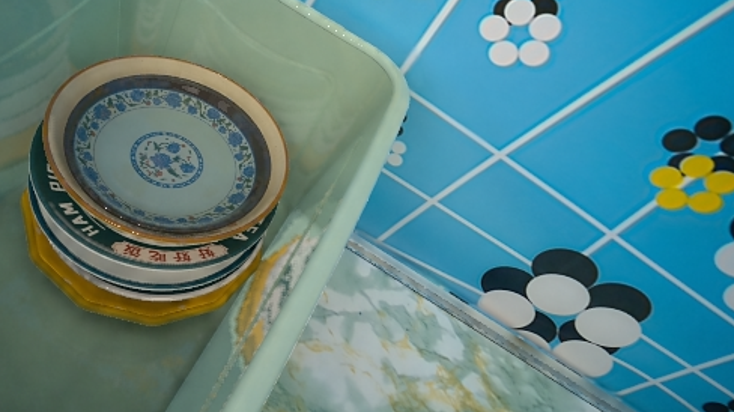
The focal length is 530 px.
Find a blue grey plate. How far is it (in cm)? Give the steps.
Location: (148, 145)
Opposite edges: (66, 121), (267, 188)
Span in the image = sqrt((267 - 66)^2 + (188 - 121)^2) = 212 px
True span ≈ 15.0 cm
Distance from the camera = focal length * true span / span in the image = 530 * 15.0 / 212 = 37.5 cm
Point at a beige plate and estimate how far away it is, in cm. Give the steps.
Location: (68, 95)
Opposite edges: (45, 150), (286, 150)
Span in the image = 286 - 45 = 241 px
True span ≈ 17.5 cm
Distance from the camera = focal length * true span / span in the image = 530 * 17.5 / 241 = 38.5 cm
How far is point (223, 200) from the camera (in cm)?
39.4
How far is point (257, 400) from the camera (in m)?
0.217
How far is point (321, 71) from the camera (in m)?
0.431
